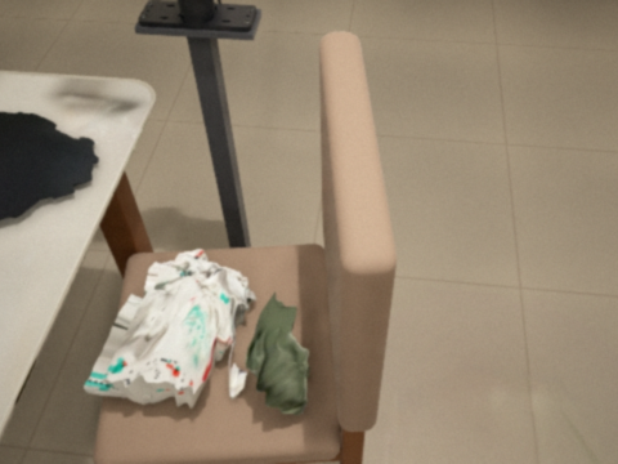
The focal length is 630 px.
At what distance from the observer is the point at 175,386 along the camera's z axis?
967mm

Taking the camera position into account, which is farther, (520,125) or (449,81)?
(449,81)

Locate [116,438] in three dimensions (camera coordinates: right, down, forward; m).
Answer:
(-0.310, 0.333, 1.020)

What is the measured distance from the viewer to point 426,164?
82.12 inches

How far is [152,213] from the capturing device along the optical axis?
198.1 centimetres

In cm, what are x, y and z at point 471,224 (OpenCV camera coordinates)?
(49.8, -2.2, 191.2)

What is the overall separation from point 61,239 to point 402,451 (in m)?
0.957

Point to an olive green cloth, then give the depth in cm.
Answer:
[291, 370], 100.5 cm

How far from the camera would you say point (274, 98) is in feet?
7.647

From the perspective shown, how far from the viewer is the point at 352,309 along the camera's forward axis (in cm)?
69.2

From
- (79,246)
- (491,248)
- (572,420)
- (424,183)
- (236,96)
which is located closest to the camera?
(79,246)

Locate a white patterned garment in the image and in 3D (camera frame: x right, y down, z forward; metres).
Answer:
(182,322), at (-0.207, 0.148, 1.034)

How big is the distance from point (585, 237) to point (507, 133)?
1.612 ft

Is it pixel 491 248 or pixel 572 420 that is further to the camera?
pixel 491 248

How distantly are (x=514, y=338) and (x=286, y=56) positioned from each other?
1.440 m

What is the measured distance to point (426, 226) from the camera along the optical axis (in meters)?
1.914

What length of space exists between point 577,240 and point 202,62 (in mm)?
1262

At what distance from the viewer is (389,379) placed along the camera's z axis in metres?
1.592

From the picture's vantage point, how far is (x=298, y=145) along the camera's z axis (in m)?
2.165
